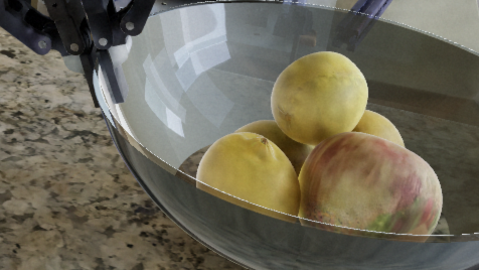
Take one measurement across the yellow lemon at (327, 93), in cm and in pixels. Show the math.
Actual size ≈ 6.0 cm
Edge pixels: (273, 116), (364, 78)
Size in pixels = √((364 - 273)² + (116 - 78)²) = 99 px
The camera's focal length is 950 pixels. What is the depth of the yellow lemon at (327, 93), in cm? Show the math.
Depth = focal length · actual size / size in pixels = 950 · 6.0 / 99 = 57.6 cm
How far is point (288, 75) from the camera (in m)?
0.583
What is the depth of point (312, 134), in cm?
57.6
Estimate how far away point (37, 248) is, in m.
0.579
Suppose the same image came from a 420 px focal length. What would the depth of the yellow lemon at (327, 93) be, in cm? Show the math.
Depth = focal length · actual size / size in pixels = 420 · 6.0 / 99 = 25.5 cm
